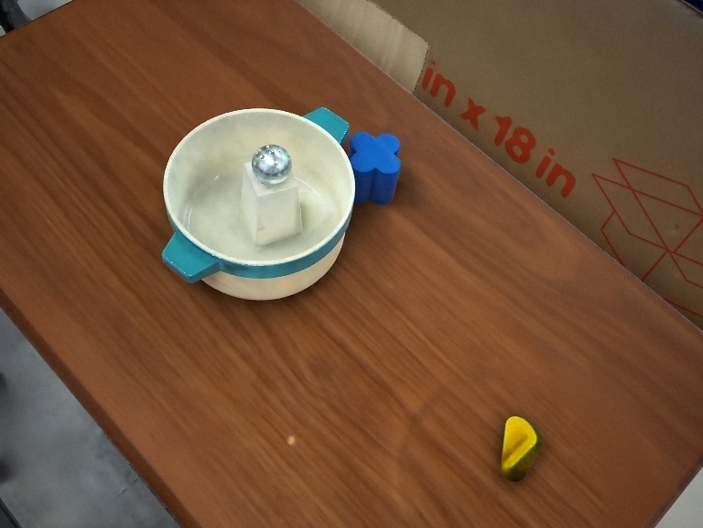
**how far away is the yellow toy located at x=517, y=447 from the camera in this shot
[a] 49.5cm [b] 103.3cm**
[a]

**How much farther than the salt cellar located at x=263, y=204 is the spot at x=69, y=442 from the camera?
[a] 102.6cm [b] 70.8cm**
[b]

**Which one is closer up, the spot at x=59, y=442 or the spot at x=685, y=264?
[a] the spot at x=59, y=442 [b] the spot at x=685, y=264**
[b]

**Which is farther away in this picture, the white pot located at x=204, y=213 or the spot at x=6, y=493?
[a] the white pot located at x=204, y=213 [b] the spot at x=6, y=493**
[b]

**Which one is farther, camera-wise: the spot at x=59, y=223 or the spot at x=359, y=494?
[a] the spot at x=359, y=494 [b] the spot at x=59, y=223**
[b]

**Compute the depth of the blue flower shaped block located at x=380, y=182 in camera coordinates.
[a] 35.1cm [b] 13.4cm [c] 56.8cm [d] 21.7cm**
[c]

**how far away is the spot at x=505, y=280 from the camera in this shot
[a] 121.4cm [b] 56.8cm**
[b]

